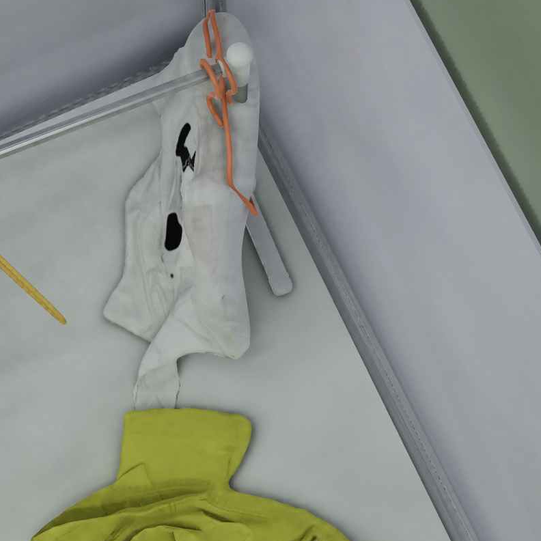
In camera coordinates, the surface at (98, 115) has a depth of 2.29m.
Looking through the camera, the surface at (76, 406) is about 2.68m away.
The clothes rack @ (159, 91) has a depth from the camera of 2.29m.
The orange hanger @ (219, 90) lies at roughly 2.30m from the camera.
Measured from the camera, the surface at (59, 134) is 2.28m away.
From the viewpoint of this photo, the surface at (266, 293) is 2.73m away.
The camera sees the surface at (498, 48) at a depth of 1.66m.
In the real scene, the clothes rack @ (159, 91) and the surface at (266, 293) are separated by 0.52m, point to point.
